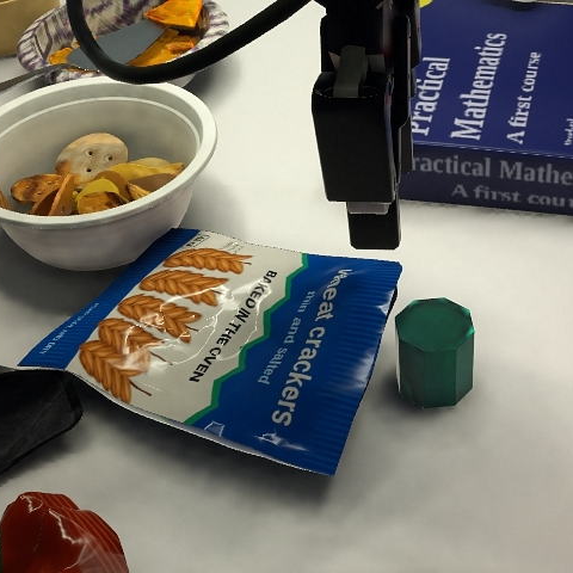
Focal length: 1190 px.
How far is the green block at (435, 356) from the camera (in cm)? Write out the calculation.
Physical span ≈ 5.4 cm
Edge pixels: (435, 298), (435, 407)
Apparent span = 407 − 298 = 109 px
Distance from the camera = focal length × physical span / apparent span = 1190 × 5.4 / 109 = 59.0 cm
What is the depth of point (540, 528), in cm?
53.4
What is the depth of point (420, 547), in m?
0.531
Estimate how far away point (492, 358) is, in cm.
62.0
